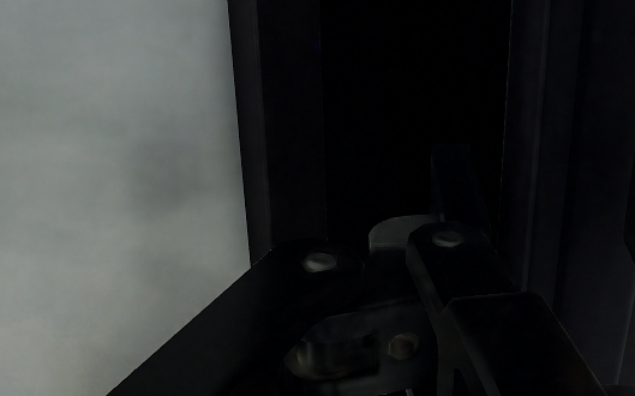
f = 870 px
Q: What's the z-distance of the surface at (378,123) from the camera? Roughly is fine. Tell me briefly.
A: The surface at (378,123) is at a depth of 58 cm.
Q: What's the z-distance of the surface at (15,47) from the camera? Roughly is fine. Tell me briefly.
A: The surface at (15,47) is at a depth of 11 cm.
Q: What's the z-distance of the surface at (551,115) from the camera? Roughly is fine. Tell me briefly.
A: The surface at (551,115) is at a depth of 15 cm.
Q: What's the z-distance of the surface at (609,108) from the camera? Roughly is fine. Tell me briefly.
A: The surface at (609,108) is at a depth of 17 cm.
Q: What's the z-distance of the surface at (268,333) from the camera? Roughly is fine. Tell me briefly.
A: The surface at (268,333) is at a depth of 11 cm.
